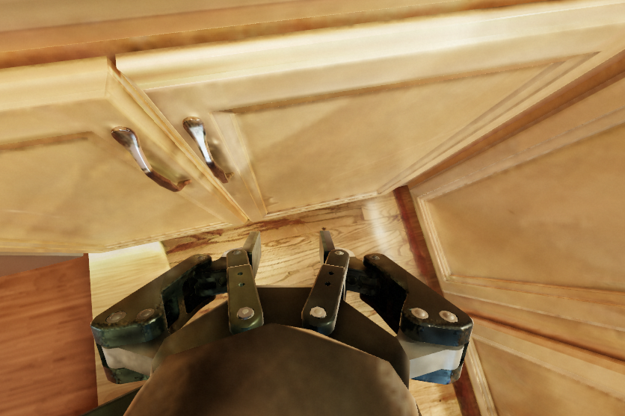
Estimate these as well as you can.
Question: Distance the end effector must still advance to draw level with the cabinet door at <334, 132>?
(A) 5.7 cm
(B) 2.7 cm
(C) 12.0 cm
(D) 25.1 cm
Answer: (C)

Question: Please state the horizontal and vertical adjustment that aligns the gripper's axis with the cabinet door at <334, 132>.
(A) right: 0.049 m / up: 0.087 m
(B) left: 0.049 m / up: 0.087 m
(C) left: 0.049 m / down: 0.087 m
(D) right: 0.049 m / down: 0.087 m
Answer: (A)

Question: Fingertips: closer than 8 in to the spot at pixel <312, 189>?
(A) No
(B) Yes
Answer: (A)

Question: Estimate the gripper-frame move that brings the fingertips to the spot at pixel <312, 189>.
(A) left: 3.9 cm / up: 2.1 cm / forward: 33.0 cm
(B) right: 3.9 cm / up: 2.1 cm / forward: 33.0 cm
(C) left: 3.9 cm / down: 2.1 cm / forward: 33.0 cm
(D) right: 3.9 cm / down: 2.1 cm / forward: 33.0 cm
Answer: (D)

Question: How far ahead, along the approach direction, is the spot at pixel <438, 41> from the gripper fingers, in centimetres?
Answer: 2.0 cm

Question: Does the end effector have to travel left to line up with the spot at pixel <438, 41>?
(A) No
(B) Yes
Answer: (A)

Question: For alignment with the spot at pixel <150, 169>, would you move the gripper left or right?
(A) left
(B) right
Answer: (A)

